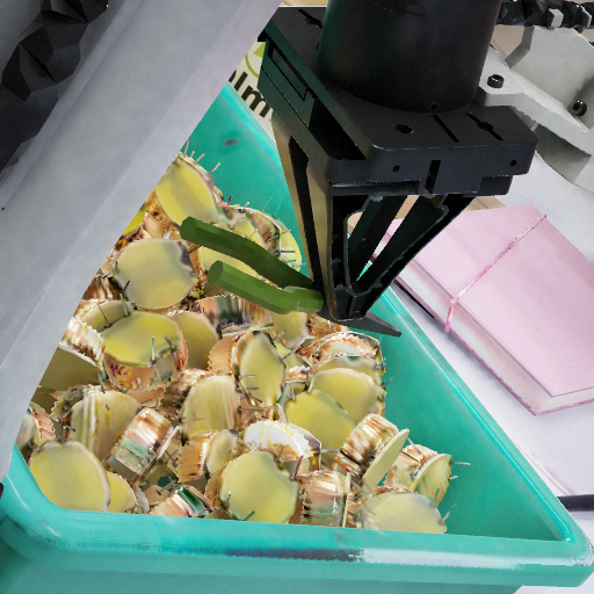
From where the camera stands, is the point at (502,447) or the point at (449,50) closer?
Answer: point at (449,50)
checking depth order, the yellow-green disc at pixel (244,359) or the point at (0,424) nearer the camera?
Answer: point at (0,424)
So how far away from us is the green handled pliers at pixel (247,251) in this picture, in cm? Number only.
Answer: 66.6
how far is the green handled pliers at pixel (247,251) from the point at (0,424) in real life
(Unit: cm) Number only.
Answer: 33.2
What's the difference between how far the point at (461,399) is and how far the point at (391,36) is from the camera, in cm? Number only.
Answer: 17.4
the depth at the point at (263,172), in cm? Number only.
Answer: 86.8
